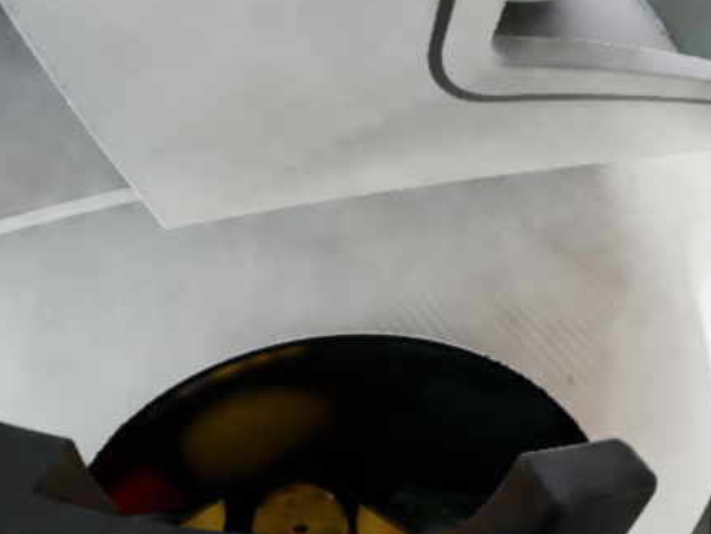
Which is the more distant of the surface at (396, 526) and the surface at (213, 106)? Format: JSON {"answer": "surface at (396, 526)"}
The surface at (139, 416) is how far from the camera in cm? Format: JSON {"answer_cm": 9.4}
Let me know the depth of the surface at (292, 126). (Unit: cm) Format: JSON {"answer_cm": 7.8}
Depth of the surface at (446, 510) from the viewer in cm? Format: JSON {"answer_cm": 12.5}
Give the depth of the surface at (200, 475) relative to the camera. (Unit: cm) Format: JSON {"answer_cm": 13.9}
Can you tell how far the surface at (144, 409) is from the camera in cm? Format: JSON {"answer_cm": 9.5}
